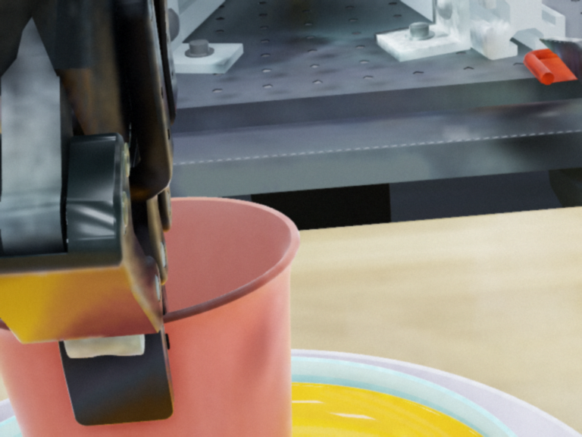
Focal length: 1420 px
what's the gap in depth from the surface at (x=70, y=298) to the surface at (x=209, y=259)
[inches]
=> 5.5
Depth reading at the surface at (x=48, y=275), in inches?
=> 8.5
Estimate the distance that separates the surface at (x=16, y=436) and the surface at (x=70, y=298). [inches]
=> 8.4
The surface at (x=16, y=436) vs the surface at (x=11, y=328): is the first one farther from the camera?
=> yes
Estimate how far from the lens the surface at (x=102, y=407) is. [inches]
=> 12.0
So how far away from us is the surface at (x=191, y=389) in this picture, in inches?
=> 12.3
